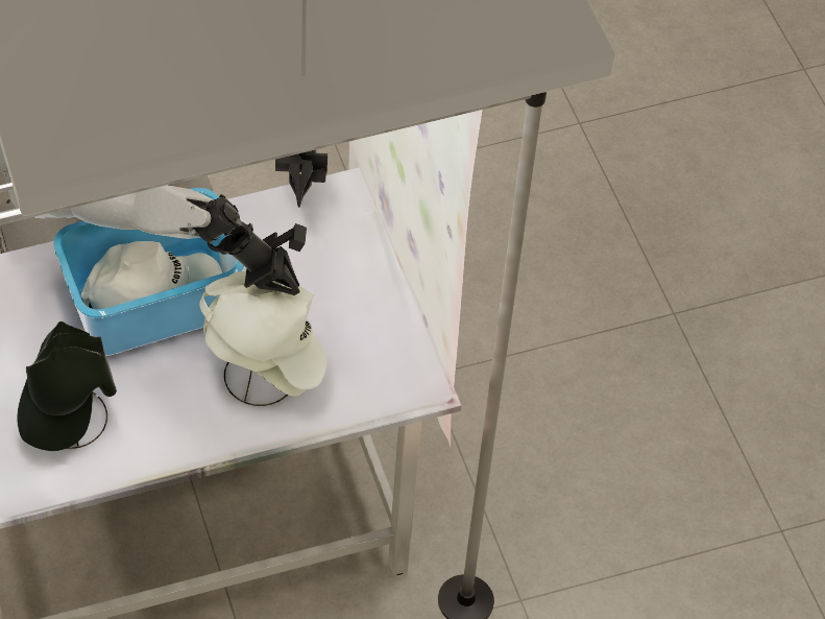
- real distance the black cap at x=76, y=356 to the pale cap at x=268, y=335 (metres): 0.35
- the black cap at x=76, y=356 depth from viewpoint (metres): 4.09
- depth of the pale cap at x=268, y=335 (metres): 4.10
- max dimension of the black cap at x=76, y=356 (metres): 0.25
